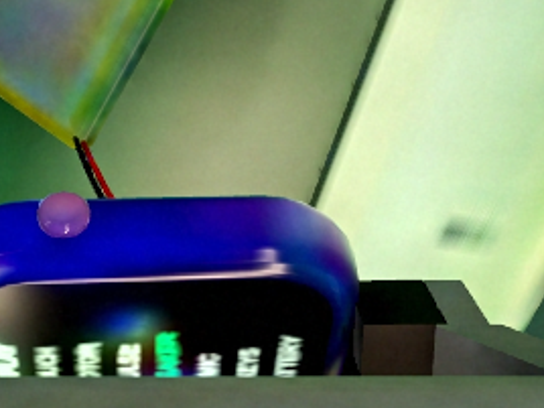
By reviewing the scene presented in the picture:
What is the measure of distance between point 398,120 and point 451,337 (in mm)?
58

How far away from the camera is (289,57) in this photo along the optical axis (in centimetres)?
19.0

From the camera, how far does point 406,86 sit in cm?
19.0

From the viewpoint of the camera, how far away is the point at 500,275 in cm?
21.6

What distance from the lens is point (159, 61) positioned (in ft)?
0.62

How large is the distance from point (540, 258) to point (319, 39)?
0.186 ft

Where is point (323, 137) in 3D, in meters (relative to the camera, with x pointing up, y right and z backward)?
(0.011, 0.008, -0.199)

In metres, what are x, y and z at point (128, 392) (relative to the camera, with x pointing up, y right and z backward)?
(-0.016, -0.012, -0.104)

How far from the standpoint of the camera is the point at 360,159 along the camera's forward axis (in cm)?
19.8

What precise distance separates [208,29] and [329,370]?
0.06m

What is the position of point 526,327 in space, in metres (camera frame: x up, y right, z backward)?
(-0.022, 0.045, -0.230)

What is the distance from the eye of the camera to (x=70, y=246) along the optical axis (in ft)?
0.46

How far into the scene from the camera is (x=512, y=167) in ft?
0.66

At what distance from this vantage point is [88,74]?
0.499 ft

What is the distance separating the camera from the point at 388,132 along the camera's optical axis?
195 mm

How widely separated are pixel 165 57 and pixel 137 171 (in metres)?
0.02
